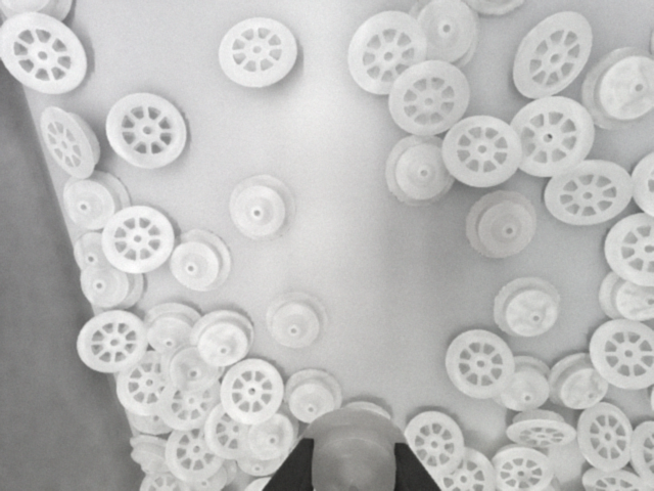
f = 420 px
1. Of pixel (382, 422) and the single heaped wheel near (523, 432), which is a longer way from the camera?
The single heaped wheel near (523, 432)
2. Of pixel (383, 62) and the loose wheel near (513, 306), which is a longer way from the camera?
The loose wheel near (513, 306)
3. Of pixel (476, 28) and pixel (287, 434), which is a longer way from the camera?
Pixel (287, 434)
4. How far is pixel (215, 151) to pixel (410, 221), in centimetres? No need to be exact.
Approx. 9 centimetres
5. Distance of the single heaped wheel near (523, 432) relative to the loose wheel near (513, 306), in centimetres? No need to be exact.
Approx. 6 centimetres
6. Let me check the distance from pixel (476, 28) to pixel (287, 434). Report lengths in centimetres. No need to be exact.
Approx. 18 centimetres
